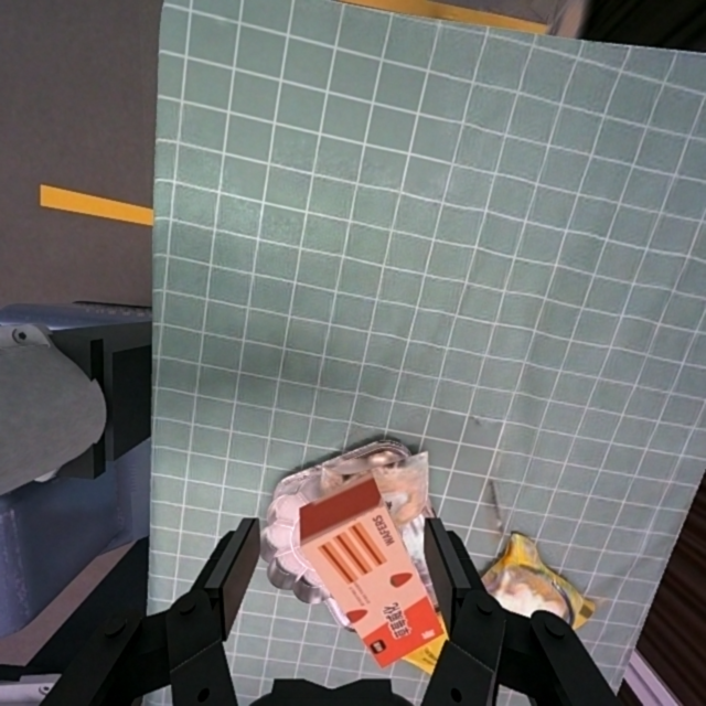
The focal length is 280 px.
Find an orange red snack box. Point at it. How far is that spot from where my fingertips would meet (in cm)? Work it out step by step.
Where the fingertips would meet: pixel (342, 527), depth ≈ 13.9 cm
Orange red snack box: pixel (381, 592), depth ≈ 29.1 cm
Ahead = object depth - fingertip depth = 29.1 - 13.9 = 15.2 cm
Right of the fingertips ≈ 3.5 cm
Down from the fingertips ≈ 16.6 cm
Straight-line distance = sqrt(ahead^2 + right^2 + down^2) = sqrt(15.2^2 + 3.5^2 + 16.6^2) = 22.8 cm
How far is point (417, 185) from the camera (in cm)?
29.0
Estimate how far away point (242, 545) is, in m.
0.12
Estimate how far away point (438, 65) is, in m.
0.27
